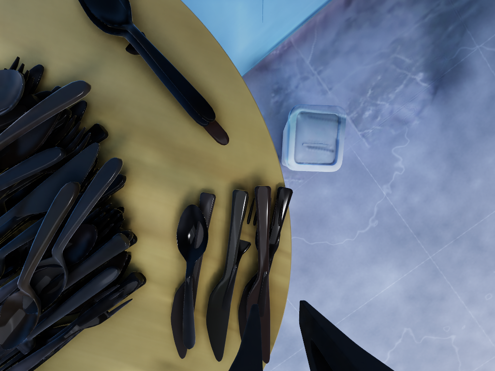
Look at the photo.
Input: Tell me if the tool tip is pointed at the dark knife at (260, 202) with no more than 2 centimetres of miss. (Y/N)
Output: N
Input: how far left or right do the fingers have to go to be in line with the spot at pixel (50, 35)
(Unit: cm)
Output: 17.6 to the left
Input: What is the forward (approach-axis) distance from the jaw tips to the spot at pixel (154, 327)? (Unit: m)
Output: 0.057
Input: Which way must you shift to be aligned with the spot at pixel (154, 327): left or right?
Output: left
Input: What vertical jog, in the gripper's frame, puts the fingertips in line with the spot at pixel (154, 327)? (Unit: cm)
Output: 7.3 down
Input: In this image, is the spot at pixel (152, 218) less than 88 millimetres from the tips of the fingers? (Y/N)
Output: N
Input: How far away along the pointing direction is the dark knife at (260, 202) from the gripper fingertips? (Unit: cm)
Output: 4.7
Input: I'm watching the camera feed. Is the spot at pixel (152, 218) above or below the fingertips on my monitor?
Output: above
